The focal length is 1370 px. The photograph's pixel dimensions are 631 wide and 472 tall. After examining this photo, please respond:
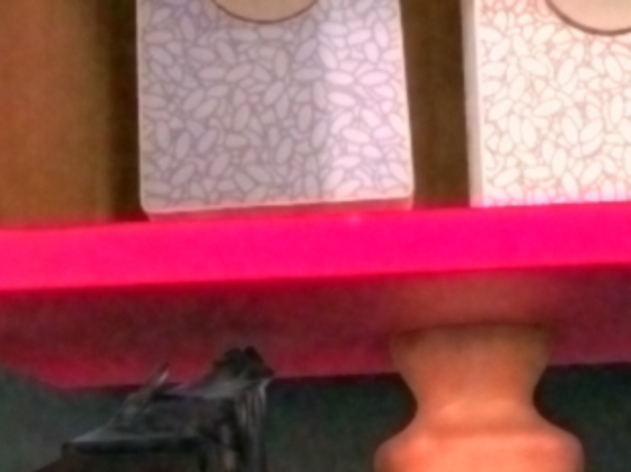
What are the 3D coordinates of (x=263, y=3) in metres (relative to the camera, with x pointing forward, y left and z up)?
(0.187, 0.007, 0.031)

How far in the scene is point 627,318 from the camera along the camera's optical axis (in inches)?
5.95

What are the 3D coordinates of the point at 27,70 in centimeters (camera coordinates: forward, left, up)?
(16.5, 3.4, 2.0)

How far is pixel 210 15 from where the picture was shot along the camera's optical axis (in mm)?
188

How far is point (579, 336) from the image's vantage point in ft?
0.547

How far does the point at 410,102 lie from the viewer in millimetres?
207

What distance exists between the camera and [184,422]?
125 millimetres

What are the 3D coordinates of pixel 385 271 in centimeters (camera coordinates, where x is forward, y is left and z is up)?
(11.6, -0.6, -0.3)

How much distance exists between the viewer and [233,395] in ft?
0.423

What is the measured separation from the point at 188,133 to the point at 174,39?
0.52 inches

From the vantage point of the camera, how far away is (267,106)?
18.5 centimetres

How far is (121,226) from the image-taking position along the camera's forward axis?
117mm

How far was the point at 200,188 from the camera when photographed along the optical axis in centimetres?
18.3
